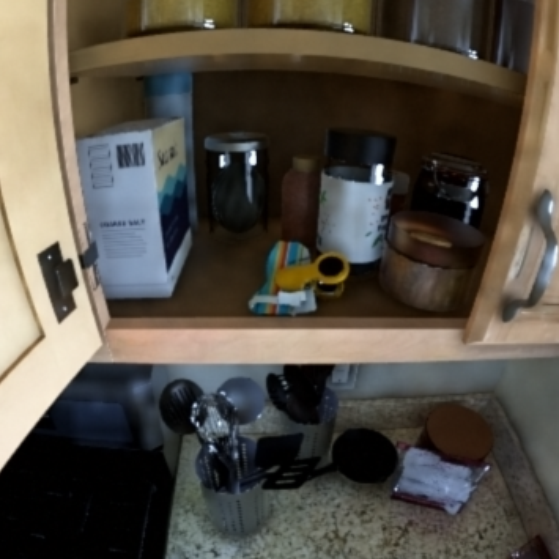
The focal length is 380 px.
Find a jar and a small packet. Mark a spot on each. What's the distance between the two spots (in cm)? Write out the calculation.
Jar: pixel (339, 221), depth ≈ 36.8 cm
Small packet: pixel (303, 282), depth ≈ 35.6 cm
Difference in the image plane ≈ 7.4 cm
Depth difference = 36.8 - 35.6 = 1.2 cm
Straight-line distance = √(difference in the image plane² + depth difference²) = √(7.4² + 1.2²) = 7.5 cm
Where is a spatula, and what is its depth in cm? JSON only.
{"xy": [306, 471], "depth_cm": 50.3}
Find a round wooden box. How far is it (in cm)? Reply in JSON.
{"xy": [411, 260], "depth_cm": 34.9}
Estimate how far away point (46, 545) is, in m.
0.578
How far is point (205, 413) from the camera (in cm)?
63.1
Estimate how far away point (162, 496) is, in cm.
70.2
